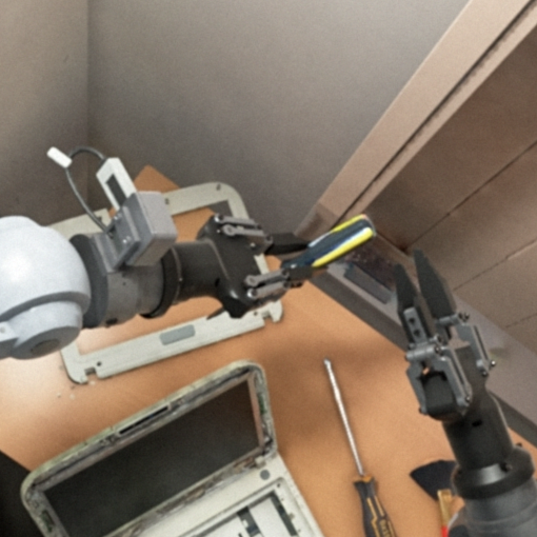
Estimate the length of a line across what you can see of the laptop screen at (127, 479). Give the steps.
Physical span ~ 23.4 cm
Edge pixels: (54, 522), (257, 405)
Apparent span = sqrt((257 - 54)**2 + (522 - 405)**2) = 234 px
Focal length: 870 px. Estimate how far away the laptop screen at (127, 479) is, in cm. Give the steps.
Depth = focal length * physical span / apparent span = 870 * 23.4 / 234 = 87.0 cm
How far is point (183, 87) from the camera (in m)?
0.999
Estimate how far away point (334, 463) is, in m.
1.040
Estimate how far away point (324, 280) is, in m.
1.242
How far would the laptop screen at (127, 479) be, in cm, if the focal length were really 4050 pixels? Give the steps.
Depth = focal length * physical span / apparent span = 4050 * 23.4 / 234 = 405.0 cm
